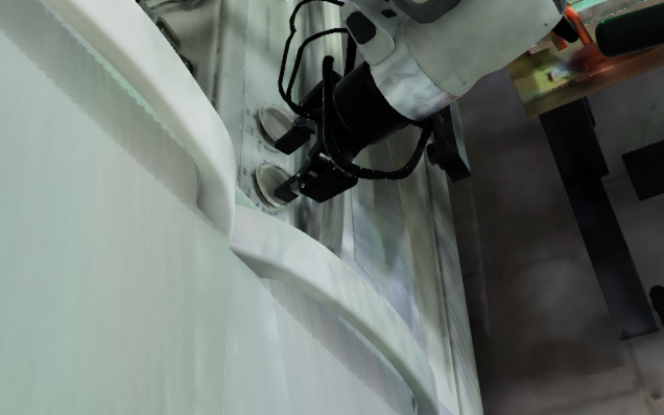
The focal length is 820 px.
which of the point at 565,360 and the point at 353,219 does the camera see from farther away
The point at 565,360.

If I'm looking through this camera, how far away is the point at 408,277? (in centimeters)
126cm.

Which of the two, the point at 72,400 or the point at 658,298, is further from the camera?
The point at 658,298.

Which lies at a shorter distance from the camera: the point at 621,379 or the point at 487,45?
The point at 487,45.

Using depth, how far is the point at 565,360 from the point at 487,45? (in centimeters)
99cm.

